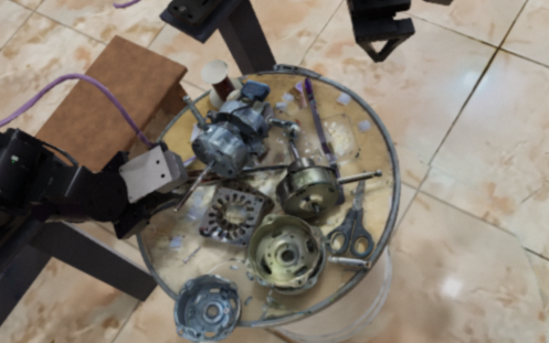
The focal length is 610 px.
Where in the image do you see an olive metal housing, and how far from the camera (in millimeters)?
(271, 247), 805 millimeters

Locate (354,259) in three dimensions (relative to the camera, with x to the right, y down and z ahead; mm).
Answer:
(103, 114, 786)

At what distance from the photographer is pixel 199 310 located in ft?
2.713

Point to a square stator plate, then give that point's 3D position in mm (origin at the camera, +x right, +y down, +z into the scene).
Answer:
(214,228), at (-81, 79, 851)

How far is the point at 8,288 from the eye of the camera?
1391 mm

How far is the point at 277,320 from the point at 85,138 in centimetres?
69.6

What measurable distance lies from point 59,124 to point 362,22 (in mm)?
866

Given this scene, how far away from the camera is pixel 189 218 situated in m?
0.888

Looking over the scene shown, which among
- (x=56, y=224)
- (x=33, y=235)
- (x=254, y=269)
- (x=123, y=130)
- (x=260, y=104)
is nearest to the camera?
(x=254, y=269)

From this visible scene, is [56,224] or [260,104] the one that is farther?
[56,224]

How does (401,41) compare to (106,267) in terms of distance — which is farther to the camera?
(106,267)

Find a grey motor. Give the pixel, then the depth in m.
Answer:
(231,138), 0.831 m

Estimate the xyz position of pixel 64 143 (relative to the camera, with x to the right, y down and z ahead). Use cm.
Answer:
(-43.7, -5.8, 131.1)

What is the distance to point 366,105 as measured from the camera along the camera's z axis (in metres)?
0.893

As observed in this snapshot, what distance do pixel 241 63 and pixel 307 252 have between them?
1.858 feet

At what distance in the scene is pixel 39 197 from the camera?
2.272 feet

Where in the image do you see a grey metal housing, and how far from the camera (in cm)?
(192,319), 82.4 cm

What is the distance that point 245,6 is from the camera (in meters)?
1.104

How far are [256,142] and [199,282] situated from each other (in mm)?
218

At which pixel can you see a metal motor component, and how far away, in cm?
[312,174], 77.9 cm

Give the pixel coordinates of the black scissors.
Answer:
(356, 208)

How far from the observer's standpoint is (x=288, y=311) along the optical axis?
0.797 m

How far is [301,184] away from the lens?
0.775 metres
